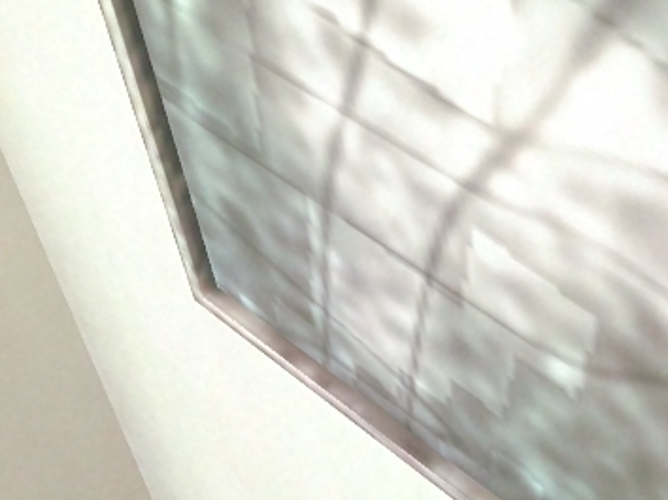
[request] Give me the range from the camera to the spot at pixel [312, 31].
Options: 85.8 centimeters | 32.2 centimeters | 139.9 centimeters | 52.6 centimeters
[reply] 32.2 centimeters
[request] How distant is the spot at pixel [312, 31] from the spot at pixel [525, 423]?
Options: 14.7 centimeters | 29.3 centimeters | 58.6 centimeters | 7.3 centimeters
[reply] 14.7 centimeters
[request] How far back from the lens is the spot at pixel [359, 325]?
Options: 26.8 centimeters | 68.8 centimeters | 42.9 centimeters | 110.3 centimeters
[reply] 42.9 centimeters
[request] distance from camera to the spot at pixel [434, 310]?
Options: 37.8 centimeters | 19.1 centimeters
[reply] 37.8 centimeters
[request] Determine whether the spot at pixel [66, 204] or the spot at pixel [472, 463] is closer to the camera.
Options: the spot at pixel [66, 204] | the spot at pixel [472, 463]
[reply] the spot at pixel [472, 463]
